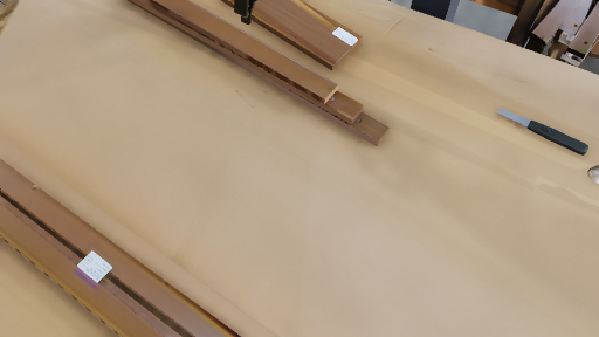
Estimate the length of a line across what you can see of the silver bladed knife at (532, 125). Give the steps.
Real size: about 20.0 cm
Edge pixels: (499, 110), (587, 151)
Size in pixels = sqrt((587 - 499)^2 + (151 - 110)^2) = 97 px
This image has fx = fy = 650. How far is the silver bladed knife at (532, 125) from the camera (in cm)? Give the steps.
Depth = focal length * real size / size in pixels = 650 * 20.0 / 97 = 134.0 cm
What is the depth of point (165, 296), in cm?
132.0
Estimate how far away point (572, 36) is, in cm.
185.9
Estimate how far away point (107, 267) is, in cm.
132.6
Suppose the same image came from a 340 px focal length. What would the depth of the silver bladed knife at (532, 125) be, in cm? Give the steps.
Depth = focal length * real size / size in pixels = 340 * 20.0 / 97 = 70.1 cm
